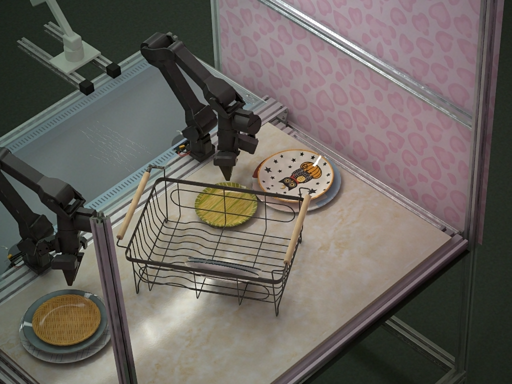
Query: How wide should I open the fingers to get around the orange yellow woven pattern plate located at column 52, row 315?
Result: about 0.18 m
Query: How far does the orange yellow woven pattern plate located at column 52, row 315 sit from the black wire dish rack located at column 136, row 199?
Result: about 0.38 m
